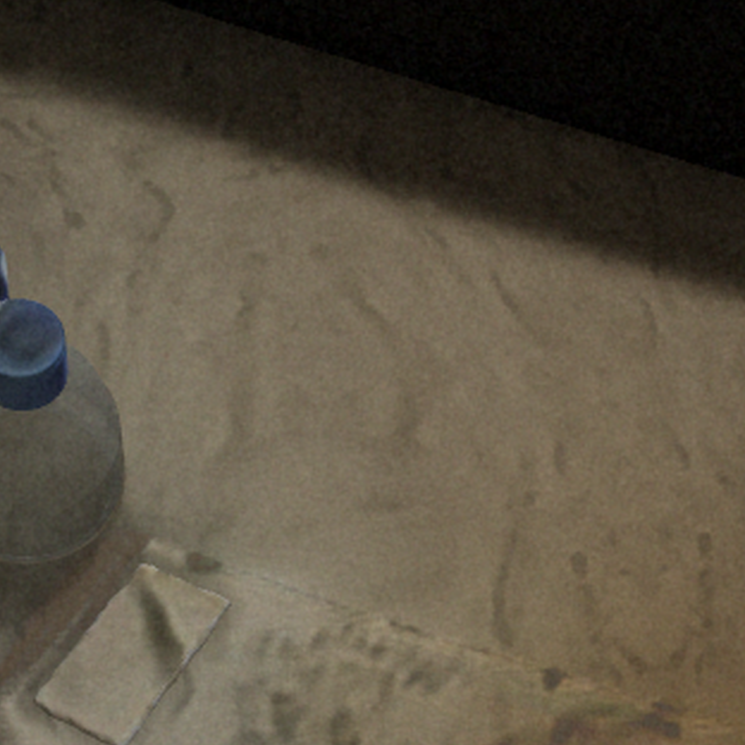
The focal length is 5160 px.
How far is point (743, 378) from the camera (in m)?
2.042
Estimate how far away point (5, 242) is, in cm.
207.9
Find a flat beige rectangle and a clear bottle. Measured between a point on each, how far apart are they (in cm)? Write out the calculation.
Flat beige rectangle: pixel (158, 631), depth: about 199.3 cm
Clear bottle: pixel (75, 483), depth: about 196.7 cm
Difference across the image: about 6.6 cm
Depth difference = 199.3 - 196.7 = 2.6 cm
Distance = sqrt(difference across the image^2 + depth difference^2) = sqrt(6.6^2 + 2.6^2) = 7.1 cm
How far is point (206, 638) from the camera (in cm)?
199.3
